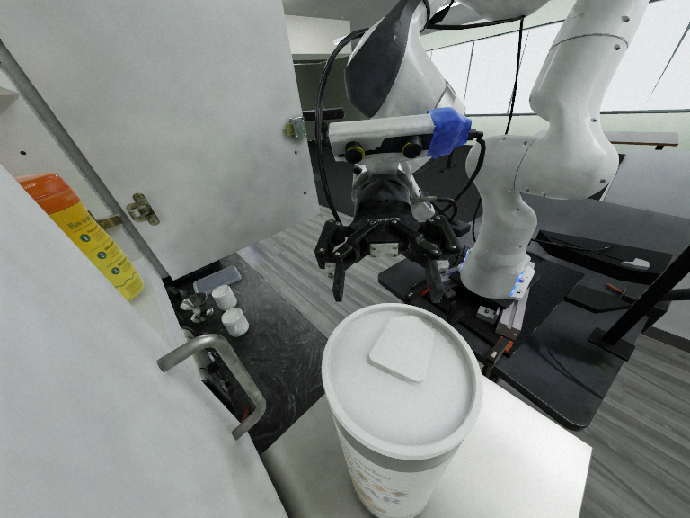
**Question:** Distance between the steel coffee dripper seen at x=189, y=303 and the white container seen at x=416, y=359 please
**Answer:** 45.1 inches

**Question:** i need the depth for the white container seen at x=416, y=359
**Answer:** 4.6 inches

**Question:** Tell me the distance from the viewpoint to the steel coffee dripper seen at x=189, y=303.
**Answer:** 39.3 inches

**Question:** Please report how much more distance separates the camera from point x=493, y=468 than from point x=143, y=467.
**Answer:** 5.8 inches

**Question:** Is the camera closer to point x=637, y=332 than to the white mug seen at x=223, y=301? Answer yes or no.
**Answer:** yes

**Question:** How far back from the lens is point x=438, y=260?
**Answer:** 8.9 inches

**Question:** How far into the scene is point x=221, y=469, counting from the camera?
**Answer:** 4.6 inches

